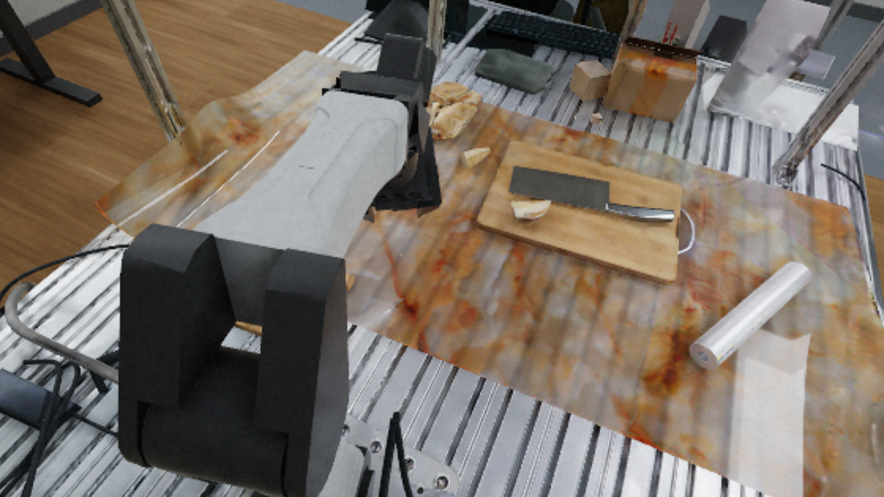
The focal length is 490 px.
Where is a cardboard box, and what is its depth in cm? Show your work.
Position in the image: (644, 70)
Edges: (612, 69), (692, 88)
Size in the image = √((692 - 612)² + (88 - 69)²) = 82 px
Real size ≈ 16.3 cm
Depth = focal length · real size / size in the image = 490 · 16.3 / 82 = 97.4 cm
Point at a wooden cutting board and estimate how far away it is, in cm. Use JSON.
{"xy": [588, 237], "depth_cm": 82.0}
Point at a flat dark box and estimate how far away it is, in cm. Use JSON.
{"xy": [30, 411], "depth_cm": 59.5}
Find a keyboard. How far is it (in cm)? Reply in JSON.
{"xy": [600, 46], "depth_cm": 121.2}
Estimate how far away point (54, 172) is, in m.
1.906
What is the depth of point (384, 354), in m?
0.691
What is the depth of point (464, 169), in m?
0.934
